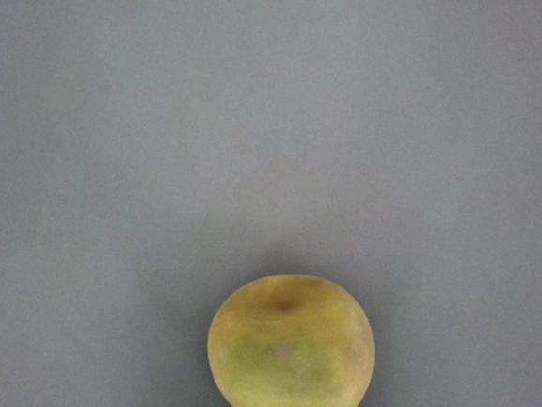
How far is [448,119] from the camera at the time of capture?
0.23 m

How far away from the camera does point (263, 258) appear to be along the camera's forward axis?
23.8 cm

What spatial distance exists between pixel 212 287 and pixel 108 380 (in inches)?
2.93

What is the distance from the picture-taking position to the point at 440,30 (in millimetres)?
234

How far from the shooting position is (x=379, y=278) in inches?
9.29

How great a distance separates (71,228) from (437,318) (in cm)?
19.8

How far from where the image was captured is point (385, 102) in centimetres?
23.5

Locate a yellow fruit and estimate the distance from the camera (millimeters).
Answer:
[280,346], 171 millimeters

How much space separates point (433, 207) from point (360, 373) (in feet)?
0.33

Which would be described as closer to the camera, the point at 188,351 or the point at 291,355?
the point at 291,355

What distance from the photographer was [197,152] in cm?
23.9

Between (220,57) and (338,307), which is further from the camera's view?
(220,57)

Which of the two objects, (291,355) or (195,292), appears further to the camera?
(195,292)

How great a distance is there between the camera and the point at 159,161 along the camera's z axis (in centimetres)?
24.0

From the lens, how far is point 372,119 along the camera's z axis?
0.773ft

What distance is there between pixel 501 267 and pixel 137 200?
19.2 cm

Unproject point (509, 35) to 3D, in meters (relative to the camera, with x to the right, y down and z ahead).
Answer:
(0.122, -0.086, 0.233)

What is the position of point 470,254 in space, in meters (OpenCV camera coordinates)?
(0.103, 0.026, 0.234)
